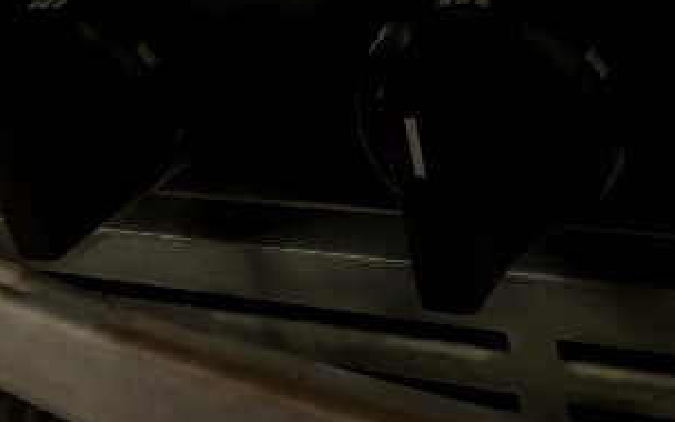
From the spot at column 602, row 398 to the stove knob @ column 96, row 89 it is 0.132 m.
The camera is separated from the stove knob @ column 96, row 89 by 0.246 m.
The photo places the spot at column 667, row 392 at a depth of 0.256 m.
